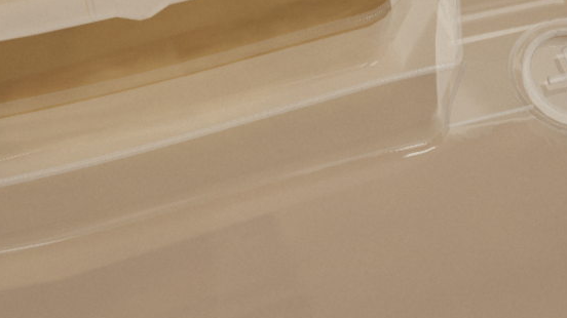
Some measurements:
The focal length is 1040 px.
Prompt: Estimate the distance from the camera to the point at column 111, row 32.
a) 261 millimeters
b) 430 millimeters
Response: a

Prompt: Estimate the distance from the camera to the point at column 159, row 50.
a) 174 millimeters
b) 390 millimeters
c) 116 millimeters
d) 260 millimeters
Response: d

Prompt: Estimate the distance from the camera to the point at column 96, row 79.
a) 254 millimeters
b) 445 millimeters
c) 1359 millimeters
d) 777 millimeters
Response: a

